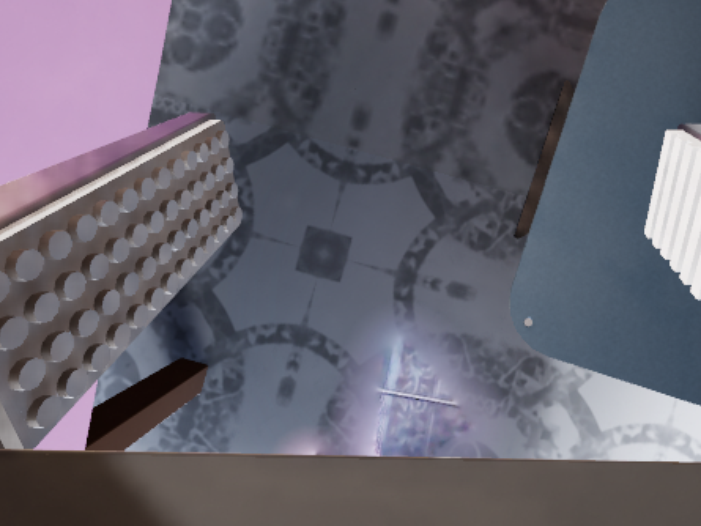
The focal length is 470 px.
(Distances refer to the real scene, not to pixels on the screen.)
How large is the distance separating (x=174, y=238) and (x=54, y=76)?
0.309 meters

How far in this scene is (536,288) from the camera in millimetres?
597

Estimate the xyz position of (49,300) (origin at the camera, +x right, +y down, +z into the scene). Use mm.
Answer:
(-30, 3, 58)

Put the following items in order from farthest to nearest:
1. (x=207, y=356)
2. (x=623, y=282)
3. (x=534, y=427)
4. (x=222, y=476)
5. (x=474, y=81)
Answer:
(x=207, y=356) → (x=534, y=427) → (x=474, y=81) → (x=623, y=282) → (x=222, y=476)

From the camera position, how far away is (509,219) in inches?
32.98

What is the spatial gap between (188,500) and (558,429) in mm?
980

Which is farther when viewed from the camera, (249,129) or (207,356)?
(207,356)

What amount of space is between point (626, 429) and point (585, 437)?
3.08 inches

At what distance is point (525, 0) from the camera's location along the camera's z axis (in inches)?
30.70

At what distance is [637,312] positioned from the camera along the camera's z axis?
572mm

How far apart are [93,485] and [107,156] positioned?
56mm

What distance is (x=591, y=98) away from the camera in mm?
549

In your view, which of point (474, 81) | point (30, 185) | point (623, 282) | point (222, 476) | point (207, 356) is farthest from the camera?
point (207, 356)

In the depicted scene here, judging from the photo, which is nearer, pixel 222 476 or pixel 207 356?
pixel 222 476

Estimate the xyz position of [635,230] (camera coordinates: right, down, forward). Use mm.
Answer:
(376, -41, 559)

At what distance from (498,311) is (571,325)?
271mm

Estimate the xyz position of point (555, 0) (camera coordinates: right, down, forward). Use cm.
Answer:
(37.8, -48.8, 76.8)

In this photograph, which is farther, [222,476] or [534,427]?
[534,427]

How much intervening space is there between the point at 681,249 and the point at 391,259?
2.701 feet

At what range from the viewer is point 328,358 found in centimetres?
94.3

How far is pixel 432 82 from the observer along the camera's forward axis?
32.92 inches

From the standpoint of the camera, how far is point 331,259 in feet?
3.012

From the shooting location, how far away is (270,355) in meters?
0.965
